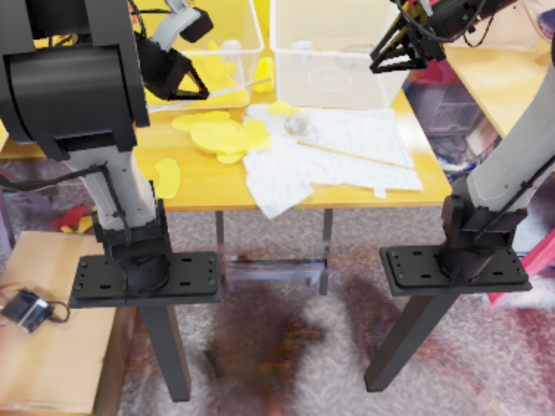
What distance separates the white cloth @ (x=292, y=166) from the brown cardboard box @ (x=64, y=387)?
~62.0 cm
Order the white cloth @ (x=292, y=166) and the point at (x=510, y=231) by distance to the camera: which is closest?
The point at (x=510, y=231)
From the camera, how far is the brown cardboard box @ (x=64, y=387)?
~82.0 cm
Please tell me whether the point at (x=92, y=83) or the point at (x=165, y=354) is farther from the camera.
The point at (x=165, y=354)
depth from camera for the point at (x=274, y=133)
~87.0 cm
